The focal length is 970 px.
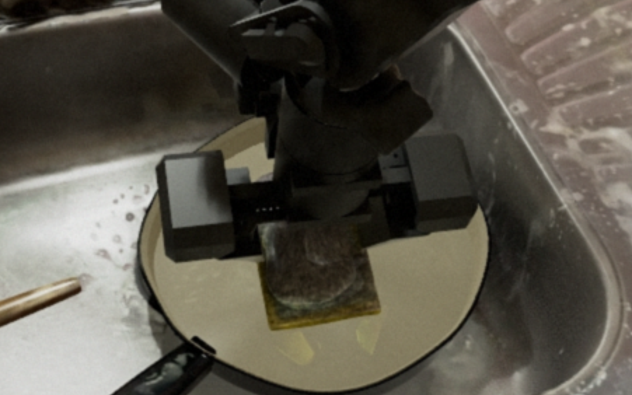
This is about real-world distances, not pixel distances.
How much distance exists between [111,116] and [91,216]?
2.95 inches

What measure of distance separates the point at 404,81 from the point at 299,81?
0.052 metres

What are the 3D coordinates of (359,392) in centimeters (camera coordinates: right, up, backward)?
(2.6, -11.7, -58.1)

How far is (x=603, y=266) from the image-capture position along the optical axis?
1.817ft

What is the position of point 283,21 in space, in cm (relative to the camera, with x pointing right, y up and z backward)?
(-1.4, 7.7, -42.5)

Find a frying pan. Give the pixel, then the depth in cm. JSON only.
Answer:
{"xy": [444, 279], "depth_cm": 64.5}

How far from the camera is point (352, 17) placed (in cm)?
40.1

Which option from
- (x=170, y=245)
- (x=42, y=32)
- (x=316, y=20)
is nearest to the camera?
(x=316, y=20)

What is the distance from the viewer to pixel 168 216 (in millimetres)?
549

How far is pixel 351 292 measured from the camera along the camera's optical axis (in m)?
0.626

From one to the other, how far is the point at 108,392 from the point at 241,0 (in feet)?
0.868

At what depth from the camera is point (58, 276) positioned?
25.75 inches

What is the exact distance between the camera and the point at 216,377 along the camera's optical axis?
0.618 meters

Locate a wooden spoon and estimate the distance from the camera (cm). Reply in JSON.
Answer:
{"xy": [27, 306], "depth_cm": 47.5}

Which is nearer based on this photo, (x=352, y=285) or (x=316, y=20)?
(x=316, y=20)

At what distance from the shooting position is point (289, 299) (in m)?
0.615

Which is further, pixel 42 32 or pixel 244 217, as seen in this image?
pixel 42 32

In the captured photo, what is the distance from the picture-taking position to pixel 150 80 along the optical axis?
2.286 ft

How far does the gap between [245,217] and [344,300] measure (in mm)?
98
